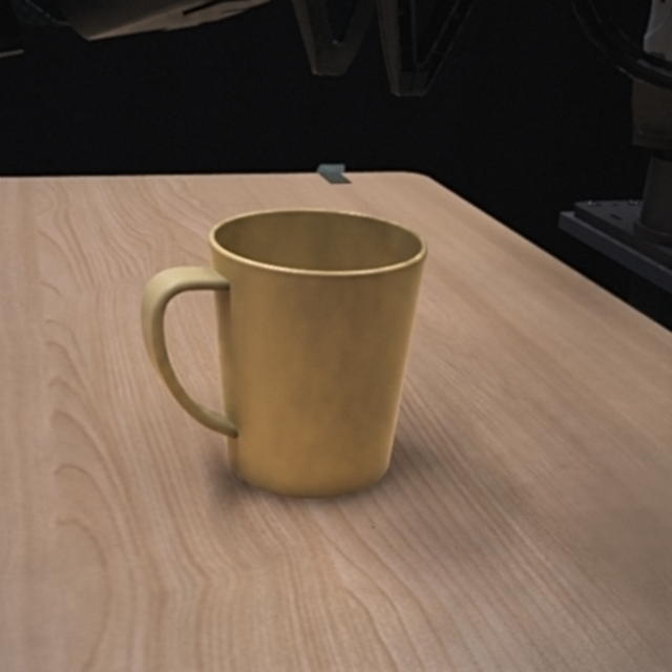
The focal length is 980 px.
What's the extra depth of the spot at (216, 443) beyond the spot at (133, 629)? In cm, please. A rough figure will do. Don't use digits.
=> Twelve centimetres
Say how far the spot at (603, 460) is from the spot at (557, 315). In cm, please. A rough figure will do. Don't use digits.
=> Eighteen centimetres
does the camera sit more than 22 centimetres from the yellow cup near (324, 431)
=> Yes
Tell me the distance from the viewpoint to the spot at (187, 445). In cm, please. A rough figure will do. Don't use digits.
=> Forty-three centimetres
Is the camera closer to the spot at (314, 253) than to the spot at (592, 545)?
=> No
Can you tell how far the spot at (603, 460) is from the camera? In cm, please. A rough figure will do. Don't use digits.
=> Forty-four centimetres
